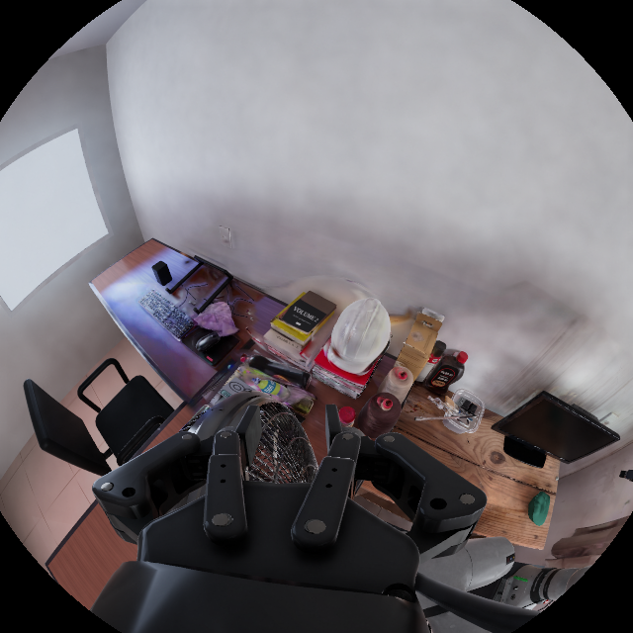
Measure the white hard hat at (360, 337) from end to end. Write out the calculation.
Actual size ≈ 27.5 cm
Edge pixels: (343, 373), (379, 300)
Size in pixels = sqrt((379 - 343)^2 + (373 - 300)^2) = 81 px
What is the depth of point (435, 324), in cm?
86.8
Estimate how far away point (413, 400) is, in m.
1.015
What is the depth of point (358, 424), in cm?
85.5
